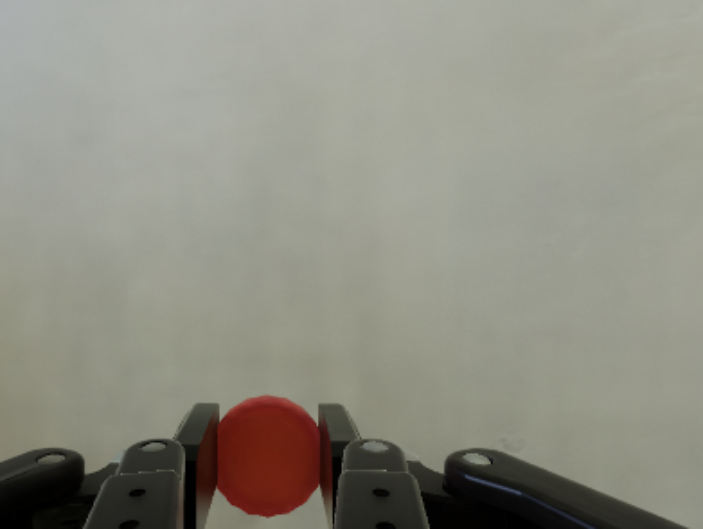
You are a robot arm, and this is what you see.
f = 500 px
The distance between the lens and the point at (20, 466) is 8.3 centimeters.
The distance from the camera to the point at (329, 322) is 28.8 centimeters.
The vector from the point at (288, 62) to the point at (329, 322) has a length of 15.4 centimeters.
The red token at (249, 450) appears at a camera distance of 14.0 centimeters.
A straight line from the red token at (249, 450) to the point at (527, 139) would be 22.6 centimeters long.
